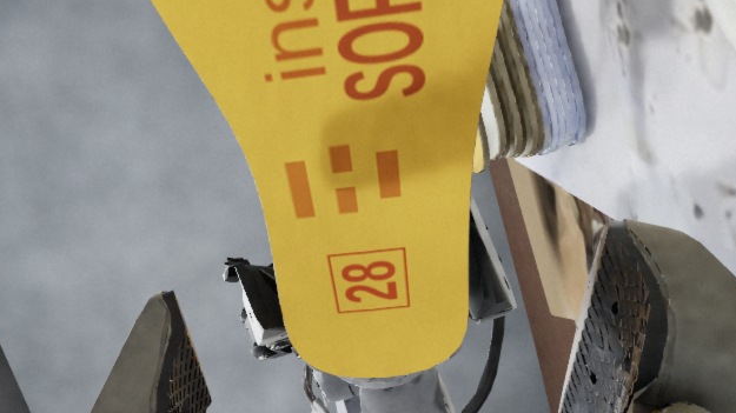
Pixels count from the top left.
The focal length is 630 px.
Current distance from fingertips to pixel (691, 199)? Report lengths in inches. Round it. Don't use digits.
Answer: nine inches
How far sideways must you move the gripper to be aligned with pixel (535, 99)? Report lengths in inches. Round it. Don't use digits.
Answer: four inches to the right
